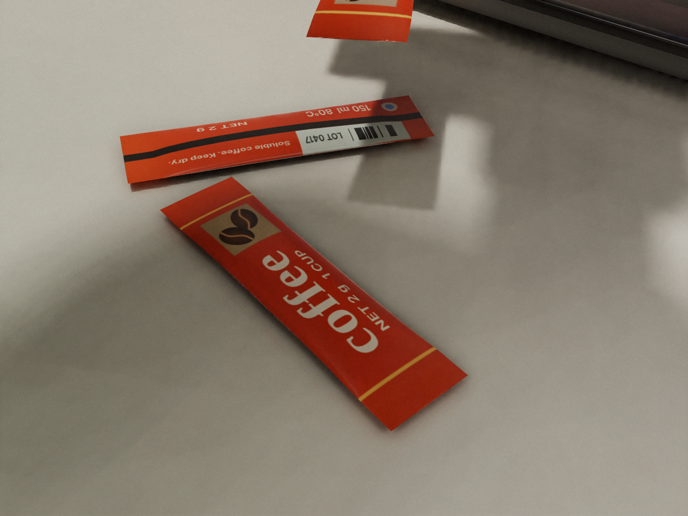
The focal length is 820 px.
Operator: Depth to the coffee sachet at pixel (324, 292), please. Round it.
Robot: It's about 21 cm away.
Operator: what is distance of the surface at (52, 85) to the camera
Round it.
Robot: 29 cm or so.
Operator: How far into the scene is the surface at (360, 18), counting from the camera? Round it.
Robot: The depth is 21 cm.
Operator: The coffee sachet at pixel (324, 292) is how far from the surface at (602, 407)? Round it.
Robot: About 7 cm, straight-line.
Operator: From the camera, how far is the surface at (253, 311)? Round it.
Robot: It's about 21 cm away.
